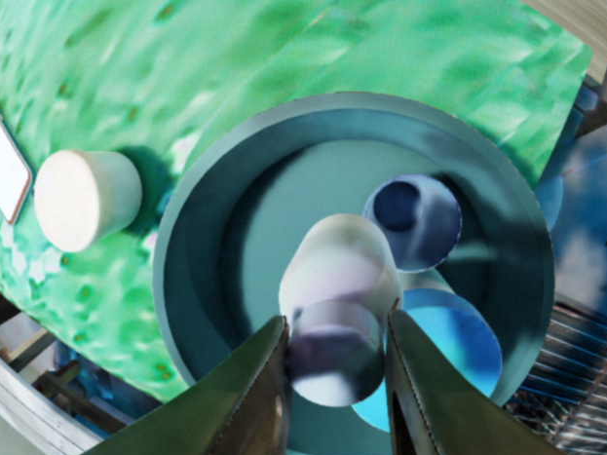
the white jar at column 81, row 185 left-right relation to gripper: Left.
the white jar at column 81, row 185 forward separation from the gripper tips along the gripper's axis: 12.5 centimetres.
